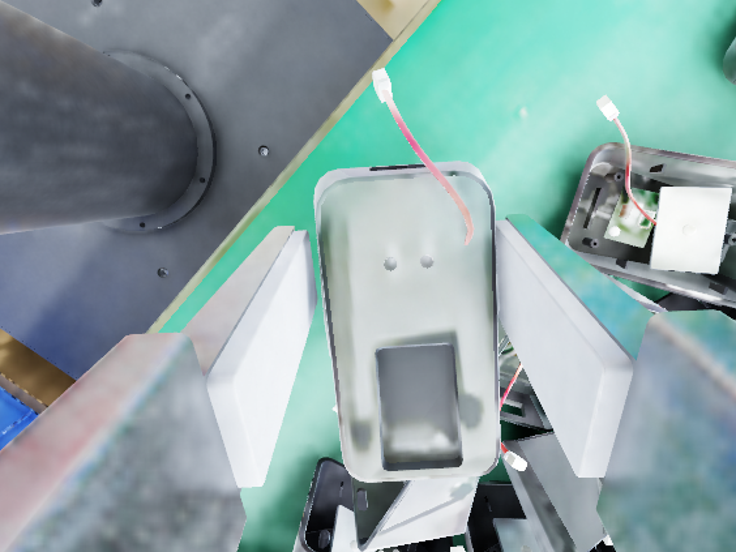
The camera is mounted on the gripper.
If I'm looking through this camera, how far away is the spot at pixel x=155, y=317? Use a full sentence. Answer: In this image, the depth of the spot at pixel x=155, y=317 is roughly 20.2 in.
What distance is the housing located at x=379, y=287 from the camera at? Use a full sentence. Answer: The depth of the housing located at x=379, y=287 is 3.1 in.
Find the depth of the spot at pixel x=423, y=78. Use a full sentence. Answer: From where the picture was taken, the spot at pixel x=423, y=78 is about 5.5 in away.
How distant is the spot at pixel x=500, y=152 from the housing located at x=379, y=287? Use a full sentence. Answer: Measured point to point, the housing located at x=379, y=287 and the spot at pixel x=500, y=152 are 3.7 in apart.
